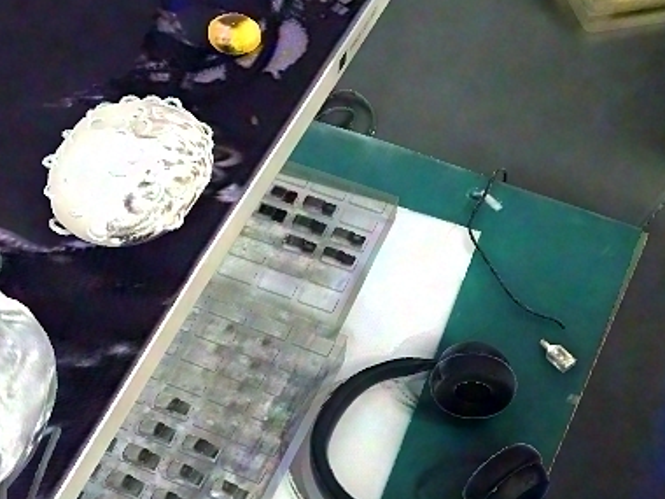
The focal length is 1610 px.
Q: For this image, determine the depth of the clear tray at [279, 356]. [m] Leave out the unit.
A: 1.33
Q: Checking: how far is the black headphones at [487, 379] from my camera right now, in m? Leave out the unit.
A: 1.30
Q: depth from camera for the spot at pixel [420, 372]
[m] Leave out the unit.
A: 1.34
